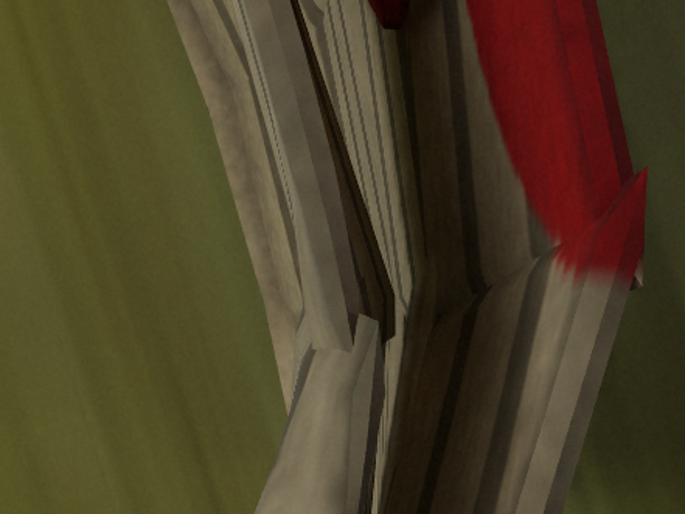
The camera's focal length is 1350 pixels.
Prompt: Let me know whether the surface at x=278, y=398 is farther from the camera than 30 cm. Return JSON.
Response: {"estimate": true}

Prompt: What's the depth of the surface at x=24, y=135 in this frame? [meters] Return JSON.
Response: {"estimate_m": 0.476}

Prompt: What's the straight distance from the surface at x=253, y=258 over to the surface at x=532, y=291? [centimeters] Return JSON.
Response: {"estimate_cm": 26.6}

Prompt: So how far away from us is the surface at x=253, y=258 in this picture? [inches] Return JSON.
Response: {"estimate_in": 15.7}

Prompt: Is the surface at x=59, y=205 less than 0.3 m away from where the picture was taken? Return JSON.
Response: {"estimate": false}

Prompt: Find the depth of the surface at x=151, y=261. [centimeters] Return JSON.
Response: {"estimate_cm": 46.3}

